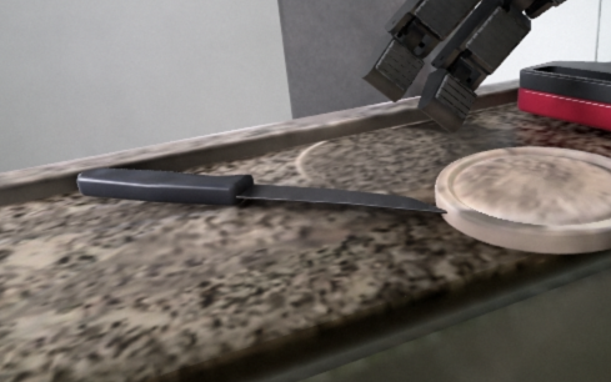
(1) Give me the range from the camera to the knife at pixel (180, 194). I need it in cm. Round it.
Solution: 27
(2) Camera distance of point (414, 70) in cm? Round it.
Solution: 28
(3) Nearer to camera: point (484, 24), or point (589, 75)?
Solution: point (484, 24)
(4) Guess how far point (352, 36) is from the lens. I need it in cm. Round it.
Solution: 44
(5) What's the as-the-crow-flies distance from the knife at pixel (180, 194) to point (381, 365) in cm? Round it.
Solution: 13
(6) is the camera less than 40 cm away from point (600, 338)
Reply YES or NO.
Solution: YES
